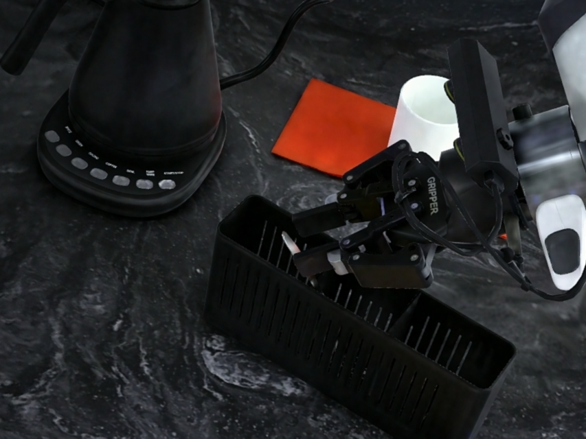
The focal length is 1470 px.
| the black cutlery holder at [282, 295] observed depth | 1.19 metres. |
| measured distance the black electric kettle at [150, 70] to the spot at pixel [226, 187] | 0.15 metres. |
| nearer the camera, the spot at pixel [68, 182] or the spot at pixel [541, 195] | The spot at pixel [541, 195]. |
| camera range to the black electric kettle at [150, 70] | 1.29 metres. |
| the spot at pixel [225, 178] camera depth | 1.39 metres. |
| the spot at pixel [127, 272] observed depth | 1.29 metres. |
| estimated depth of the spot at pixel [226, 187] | 1.39 metres. |
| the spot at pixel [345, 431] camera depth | 1.21 metres. |
